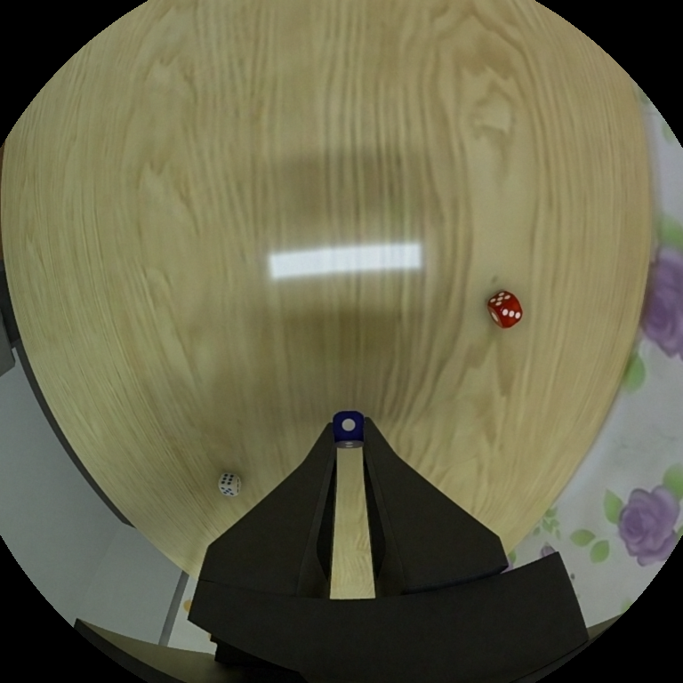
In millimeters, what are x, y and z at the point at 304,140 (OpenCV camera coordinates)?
(-17, -91, 98)

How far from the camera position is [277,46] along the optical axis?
0.074m

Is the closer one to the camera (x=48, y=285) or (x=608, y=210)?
(x=608, y=210)

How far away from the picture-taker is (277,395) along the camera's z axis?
0.151 m

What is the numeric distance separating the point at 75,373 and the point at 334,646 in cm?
26.7

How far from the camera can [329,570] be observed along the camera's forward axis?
70mm

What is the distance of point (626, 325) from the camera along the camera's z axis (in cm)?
12.8

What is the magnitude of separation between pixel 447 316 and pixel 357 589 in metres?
0.458

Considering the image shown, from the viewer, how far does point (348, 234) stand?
0.380 feet

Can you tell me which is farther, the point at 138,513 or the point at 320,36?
the point at 138,513

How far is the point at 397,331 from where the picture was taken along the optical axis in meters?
0.134

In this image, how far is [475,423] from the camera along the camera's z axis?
0.159 metres

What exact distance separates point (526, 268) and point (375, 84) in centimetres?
12.1

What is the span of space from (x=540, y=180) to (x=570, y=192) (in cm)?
2.5

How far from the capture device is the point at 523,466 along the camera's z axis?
18.1 cm

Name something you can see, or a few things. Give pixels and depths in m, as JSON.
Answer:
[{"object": "blue die", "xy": [343, 437], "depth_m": 0.094}, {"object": "red die", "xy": [503, 317], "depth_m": 0.115}]

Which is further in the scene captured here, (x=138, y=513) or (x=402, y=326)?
(x=138, y=513)

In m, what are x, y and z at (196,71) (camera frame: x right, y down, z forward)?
(-0.077, -0.143, 0.076)
